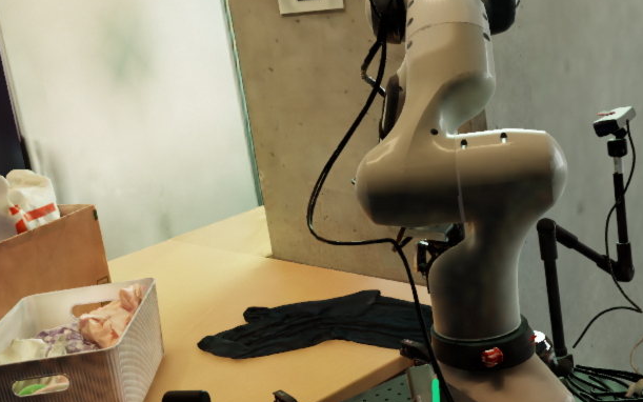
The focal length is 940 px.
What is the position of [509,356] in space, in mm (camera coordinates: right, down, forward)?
(229, 189, 1145)

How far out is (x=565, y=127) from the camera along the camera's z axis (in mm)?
2079

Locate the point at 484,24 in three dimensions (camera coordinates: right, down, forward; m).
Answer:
(0.210, -0.227, 1.215)

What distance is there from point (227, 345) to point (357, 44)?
2.332 ft

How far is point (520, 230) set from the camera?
3.722 feet

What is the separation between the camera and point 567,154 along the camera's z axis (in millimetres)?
2092

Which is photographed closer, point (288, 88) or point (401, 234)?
point (401, 234)

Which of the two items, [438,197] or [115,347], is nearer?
[438,197]

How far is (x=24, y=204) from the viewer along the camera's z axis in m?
2.14

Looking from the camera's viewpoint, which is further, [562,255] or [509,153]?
[562,255]

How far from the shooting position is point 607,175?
2210 mm

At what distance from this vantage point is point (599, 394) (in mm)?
1377

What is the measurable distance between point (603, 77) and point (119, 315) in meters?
1.21

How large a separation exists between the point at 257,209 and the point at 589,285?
1.23 m

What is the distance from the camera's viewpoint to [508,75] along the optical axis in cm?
192.8

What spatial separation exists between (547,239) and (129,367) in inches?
29.58

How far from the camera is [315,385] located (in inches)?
66.33
